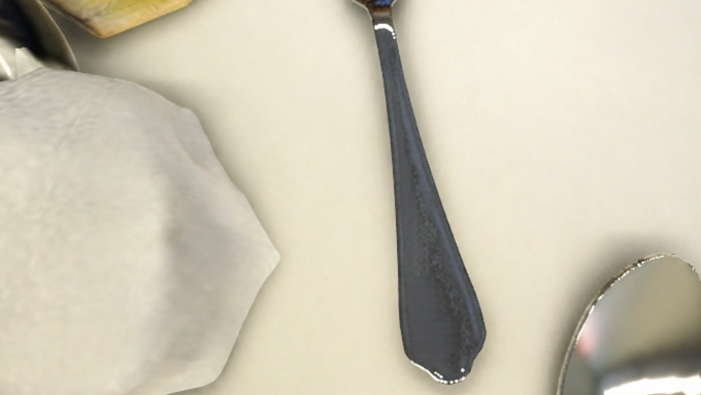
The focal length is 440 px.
Estimate the camera's range to the metal utensil seen at (454, 331). Answer in cm. Return JSON.
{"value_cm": 11.8}

Estimate the camera's range to the spot at (161, 316). Answer in cm. Return JSON.
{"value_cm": 11.0}

Depth check: is the spot at (255, 257) in front of the spot at (59, 392) from the camera's point of view? Return JSON.
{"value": false}

Is distance camera to the metal spoon seen at (658, 371) smaller than 20cm? Return JSON.
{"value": true}

What's the distance to the spot at (188, 212) from the camera position in cm? Return JSON.
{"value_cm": 11.7}

What's the depth of the spot at (61, 321) in this frame in cm? Return JSON.
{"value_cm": 10.7}

